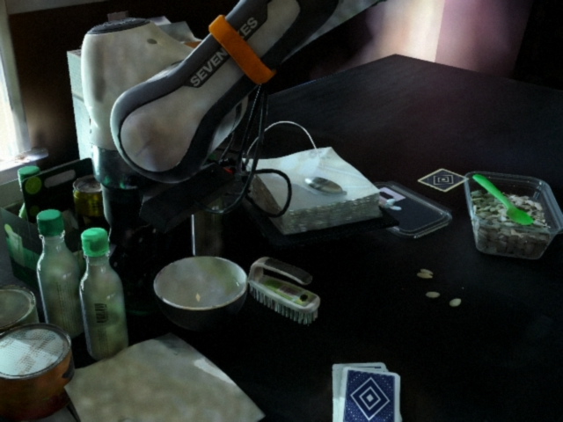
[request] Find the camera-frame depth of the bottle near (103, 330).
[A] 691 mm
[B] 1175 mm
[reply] A
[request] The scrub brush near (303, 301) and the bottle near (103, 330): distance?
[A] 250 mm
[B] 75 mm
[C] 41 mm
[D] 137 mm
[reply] A
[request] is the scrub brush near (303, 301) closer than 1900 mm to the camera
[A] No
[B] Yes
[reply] B
